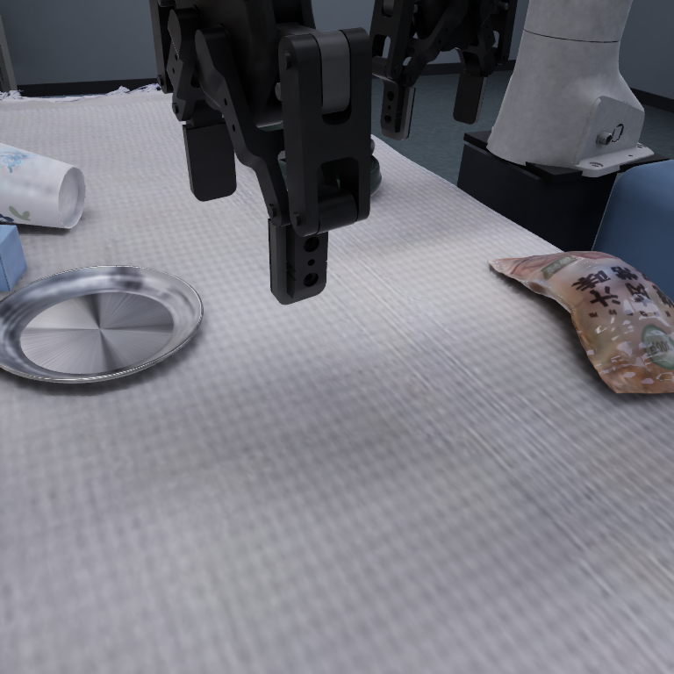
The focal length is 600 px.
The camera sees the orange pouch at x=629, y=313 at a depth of 40.9 cm.
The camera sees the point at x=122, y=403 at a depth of 34.6 cm.
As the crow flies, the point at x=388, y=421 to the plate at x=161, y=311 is 18.4 cm.
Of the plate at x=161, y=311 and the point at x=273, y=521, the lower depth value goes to the point at x=273, y=521.
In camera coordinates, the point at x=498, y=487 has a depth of 31.1 cm.
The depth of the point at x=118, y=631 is 23.8 cm.
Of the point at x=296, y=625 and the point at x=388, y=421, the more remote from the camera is the point at x=388, y=421.
